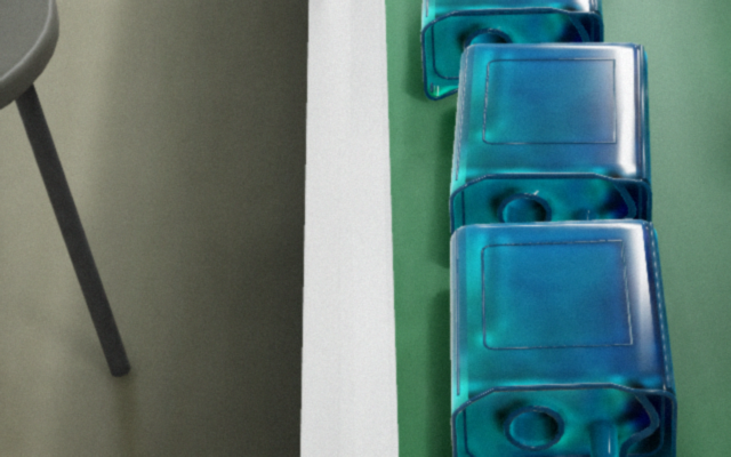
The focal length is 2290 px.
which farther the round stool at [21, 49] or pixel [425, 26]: The round stool at [21, 49].
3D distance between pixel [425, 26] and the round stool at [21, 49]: 90.4 centimetres.
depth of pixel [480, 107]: 107.0 centimetres.
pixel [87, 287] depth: 219.3 centimetres.
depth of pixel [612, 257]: 97.7 centimetres.
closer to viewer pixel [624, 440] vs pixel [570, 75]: Pixel [624, 440].
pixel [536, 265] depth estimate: 97.6 centimetres.
